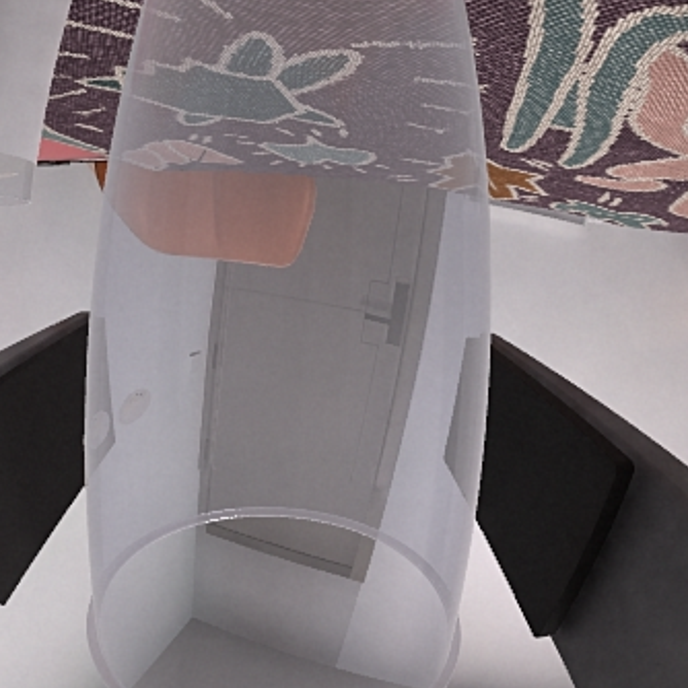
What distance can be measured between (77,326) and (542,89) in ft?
0.720

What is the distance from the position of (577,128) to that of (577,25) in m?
0.110

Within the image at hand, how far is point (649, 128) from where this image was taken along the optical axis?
188 millimetres

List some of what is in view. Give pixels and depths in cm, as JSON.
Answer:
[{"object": "frosted clear cup", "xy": [324, 410], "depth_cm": 4.6}]

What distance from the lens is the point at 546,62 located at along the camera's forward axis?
0.527 feet

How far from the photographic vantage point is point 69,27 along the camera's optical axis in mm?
155

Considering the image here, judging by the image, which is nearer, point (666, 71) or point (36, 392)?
point (36, 392)

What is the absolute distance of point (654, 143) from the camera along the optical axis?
0.204m

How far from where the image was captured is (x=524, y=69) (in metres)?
0.173

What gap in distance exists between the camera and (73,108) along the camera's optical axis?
0.280 m

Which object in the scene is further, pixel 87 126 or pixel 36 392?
pixel 87 126

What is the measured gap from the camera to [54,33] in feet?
0.301

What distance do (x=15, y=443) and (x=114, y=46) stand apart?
0.223 m

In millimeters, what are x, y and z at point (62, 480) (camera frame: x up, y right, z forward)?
(-23, -46, 65)

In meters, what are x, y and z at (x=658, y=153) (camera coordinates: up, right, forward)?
(0.112, 0.187, 0.215)

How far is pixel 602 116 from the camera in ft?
0.642

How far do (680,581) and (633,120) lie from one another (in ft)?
0.772

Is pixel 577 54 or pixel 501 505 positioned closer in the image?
pixel 501 505
